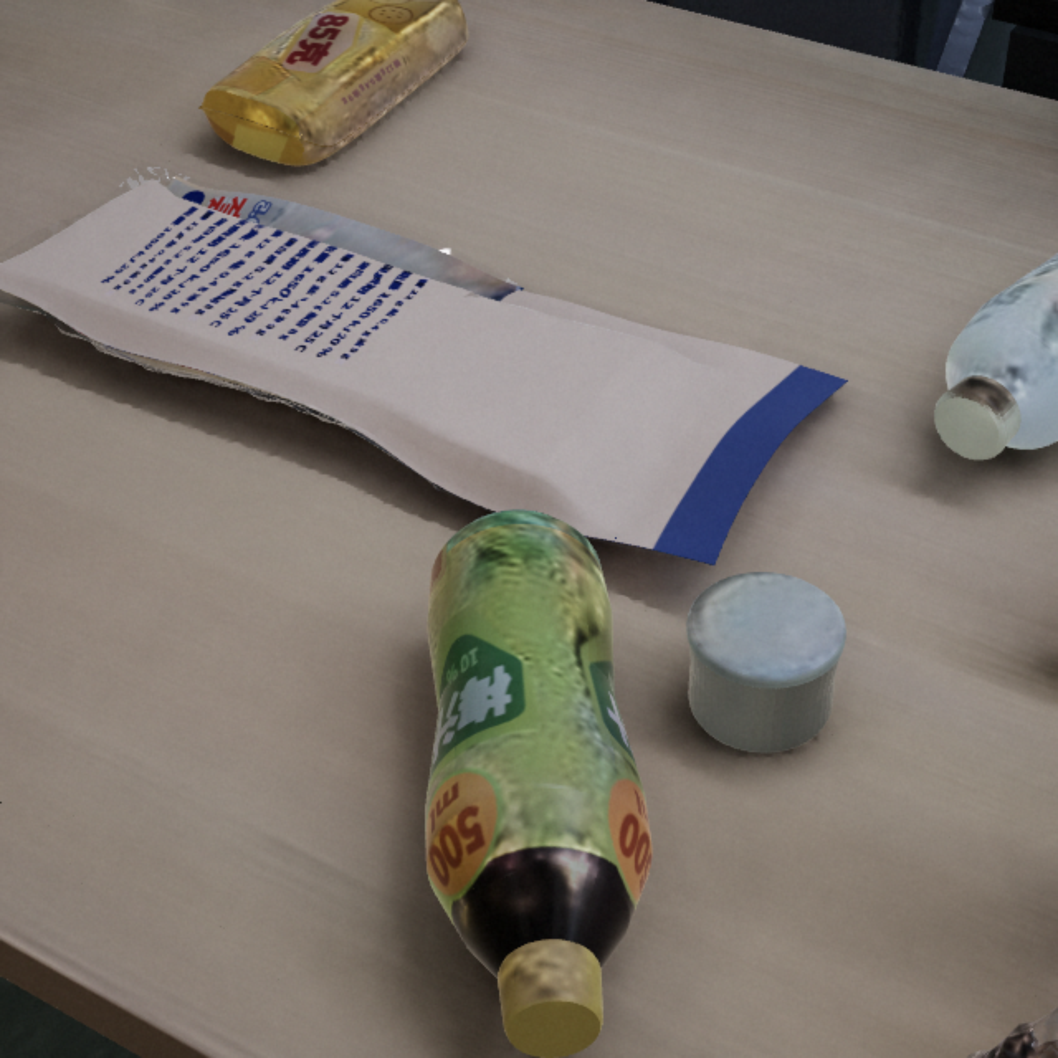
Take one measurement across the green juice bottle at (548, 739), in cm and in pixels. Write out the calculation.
Actual size ~ 6.1 cm
Edge pixels: (433, 750), (626, 732)
Size in pixels = sqrt((626 - 433)**2 + (750 - 732)**2) = 194 px
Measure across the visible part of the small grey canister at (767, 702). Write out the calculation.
Actual size ~ 4.9 cm
Edge pixels: (689, 696), (831, 708)
Size in pixels = sqrt((831 - 689)**2 + (708 - 696)**2) = 143 px
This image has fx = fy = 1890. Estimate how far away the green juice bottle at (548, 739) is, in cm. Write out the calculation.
Distance = focal length * actual size / size in pixels = 1890 * 6.1 / 194 = 59.4 cm
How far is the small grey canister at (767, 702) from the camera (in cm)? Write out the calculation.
Distance = focal length * actual size / size in pixels = 1890 * 4.9 / 143 = 64.8 cm
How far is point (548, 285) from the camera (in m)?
0.89
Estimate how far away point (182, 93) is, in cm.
104.1
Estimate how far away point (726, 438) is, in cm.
76.7
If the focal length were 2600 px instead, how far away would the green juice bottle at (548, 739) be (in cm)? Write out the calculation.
Distance = focal length * actual size / size in pixels = 2600 * 6.1 / 194 = 81.8 cm
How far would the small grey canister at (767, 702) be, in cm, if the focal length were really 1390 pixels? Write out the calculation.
Distance = focal length * actual size / size in pixels = 1390 * 4.9 / 143 = 47.6 cm
